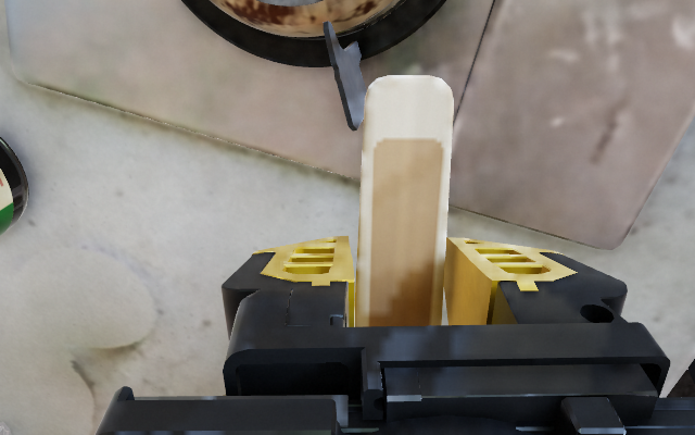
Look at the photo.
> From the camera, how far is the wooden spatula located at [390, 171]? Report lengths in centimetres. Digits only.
15.1
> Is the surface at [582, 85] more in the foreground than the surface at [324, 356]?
No
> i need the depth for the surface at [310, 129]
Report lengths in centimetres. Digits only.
35.6
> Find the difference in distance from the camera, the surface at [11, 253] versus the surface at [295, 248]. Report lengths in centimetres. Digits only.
32.4
